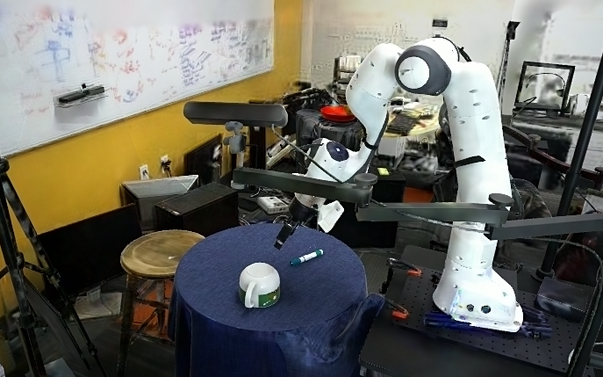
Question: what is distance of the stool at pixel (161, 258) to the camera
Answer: 1.80 m.

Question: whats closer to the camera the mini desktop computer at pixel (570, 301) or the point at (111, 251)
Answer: The mini desktop computer at pixel (570, 301).

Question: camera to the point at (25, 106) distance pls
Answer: 2.07 m.

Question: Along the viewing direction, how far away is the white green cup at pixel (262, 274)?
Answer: 1.33 m.

